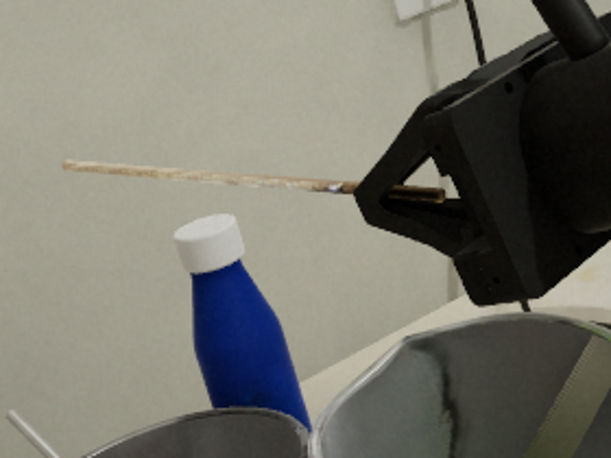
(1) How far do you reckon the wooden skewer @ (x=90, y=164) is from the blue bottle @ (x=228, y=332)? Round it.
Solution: ~17 centimetres
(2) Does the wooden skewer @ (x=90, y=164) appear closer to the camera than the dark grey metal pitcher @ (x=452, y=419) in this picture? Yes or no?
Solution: Yes
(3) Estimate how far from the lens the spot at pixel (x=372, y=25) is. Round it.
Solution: ~110 centimetres
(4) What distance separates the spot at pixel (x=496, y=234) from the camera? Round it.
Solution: ~39 centimetres
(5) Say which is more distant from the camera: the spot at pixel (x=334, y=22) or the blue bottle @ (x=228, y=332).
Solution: The spot at pixel (x=334, y=22)
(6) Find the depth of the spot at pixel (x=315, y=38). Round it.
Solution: ~107 centimetres
